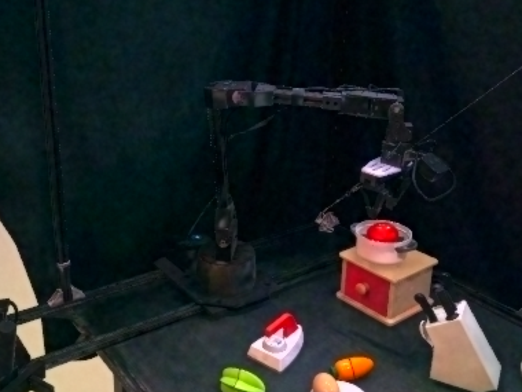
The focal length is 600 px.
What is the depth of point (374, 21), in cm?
141.2
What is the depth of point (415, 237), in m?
1.426
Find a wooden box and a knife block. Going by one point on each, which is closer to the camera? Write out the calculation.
Wooden box: at (375, 296), depth: about 123.1 cm
Knife block: at (470, 350), depth: about 100.0 cm
Depths: 100.0 < 123.1
Closer to the camera: knife block
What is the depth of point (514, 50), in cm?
114.6
